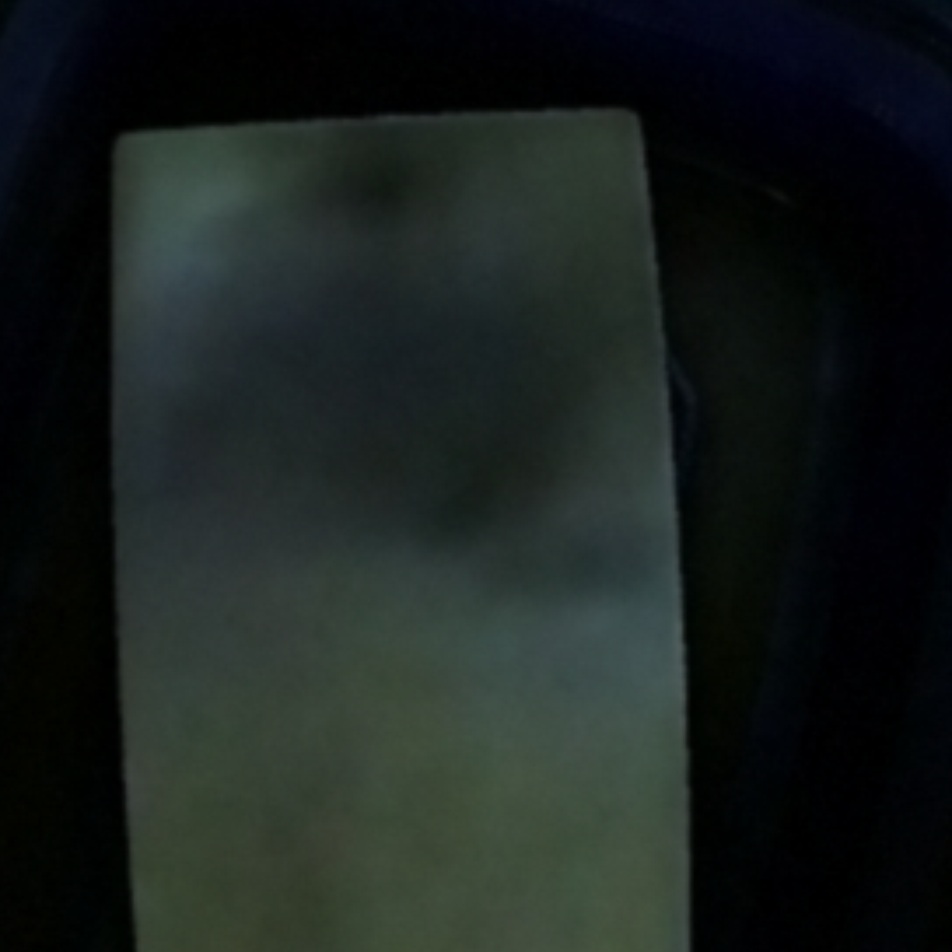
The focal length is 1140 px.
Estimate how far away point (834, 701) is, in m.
0.138
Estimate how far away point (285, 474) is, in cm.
13.2
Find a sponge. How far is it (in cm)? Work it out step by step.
Position in the image: (281, 351)
Endpoints: (115, 587), (678, 563)
Apparent size = √((678 − 115)² + (587 − 563)²) = 564 px
Actual size ≈ 6.6 cm
Depth = focal length × actual size / apparent size = 1140 × 6.6 / 564 = 13.3 cm
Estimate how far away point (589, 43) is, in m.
0.145
